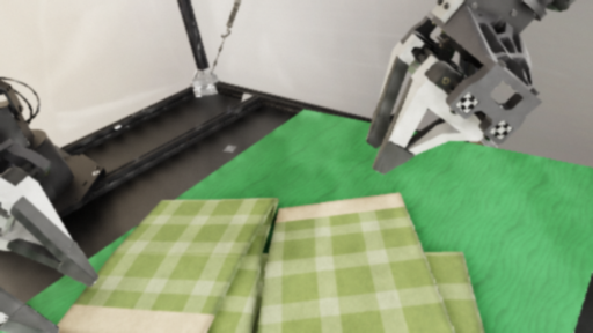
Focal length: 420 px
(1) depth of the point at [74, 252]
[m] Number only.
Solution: 0.301
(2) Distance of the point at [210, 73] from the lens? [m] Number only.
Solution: 0.902
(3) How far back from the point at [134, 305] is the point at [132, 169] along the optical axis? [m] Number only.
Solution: 0.343
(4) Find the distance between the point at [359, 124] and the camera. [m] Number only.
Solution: 0.518
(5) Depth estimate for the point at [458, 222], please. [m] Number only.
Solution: 0.348
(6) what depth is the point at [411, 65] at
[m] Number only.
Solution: 0.347
